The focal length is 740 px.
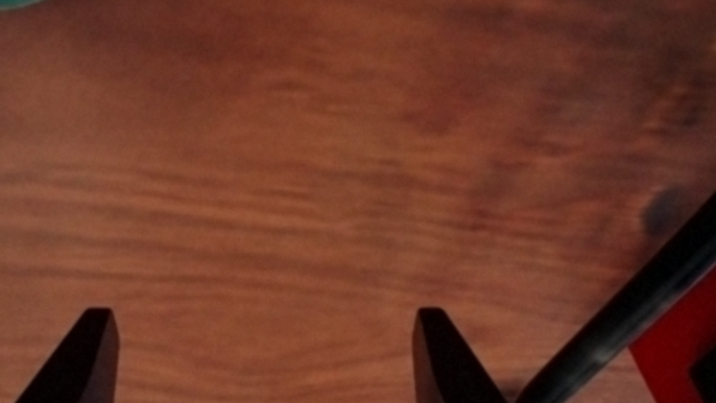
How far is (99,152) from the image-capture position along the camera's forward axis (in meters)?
0.137

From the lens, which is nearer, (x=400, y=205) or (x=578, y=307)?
(x=400, y=205)

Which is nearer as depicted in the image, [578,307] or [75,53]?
[75,53]

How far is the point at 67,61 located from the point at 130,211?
4.0cm

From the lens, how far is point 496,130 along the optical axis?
0.154 metres

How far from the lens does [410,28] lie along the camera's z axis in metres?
0.130

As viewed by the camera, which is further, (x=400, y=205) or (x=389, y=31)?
(x=400, y=205)

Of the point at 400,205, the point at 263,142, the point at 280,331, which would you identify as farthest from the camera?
the point at 280,331

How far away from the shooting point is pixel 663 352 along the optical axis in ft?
0.701

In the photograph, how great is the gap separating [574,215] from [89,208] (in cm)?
11.0

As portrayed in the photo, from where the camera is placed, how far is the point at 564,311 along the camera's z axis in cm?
21.4

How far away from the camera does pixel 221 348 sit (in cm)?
19.6

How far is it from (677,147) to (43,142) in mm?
132

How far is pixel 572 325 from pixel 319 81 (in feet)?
0.405

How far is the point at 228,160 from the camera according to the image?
14.5cm

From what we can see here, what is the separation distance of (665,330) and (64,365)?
0.543 ft

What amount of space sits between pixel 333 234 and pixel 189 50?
0.060 m

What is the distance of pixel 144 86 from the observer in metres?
0.128

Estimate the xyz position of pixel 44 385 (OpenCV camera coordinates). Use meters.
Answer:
(-0.045, 0.027, 0.105)

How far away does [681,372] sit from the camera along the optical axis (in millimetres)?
208

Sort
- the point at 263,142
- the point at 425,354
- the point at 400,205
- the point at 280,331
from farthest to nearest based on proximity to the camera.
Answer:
the point at 280,331, the point at 400,205, the point at 263,142, the point at 425,354

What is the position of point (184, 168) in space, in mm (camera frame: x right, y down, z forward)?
(-35, -6, 145)

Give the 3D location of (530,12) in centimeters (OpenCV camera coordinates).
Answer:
(3.0, -3.3, 13.3)
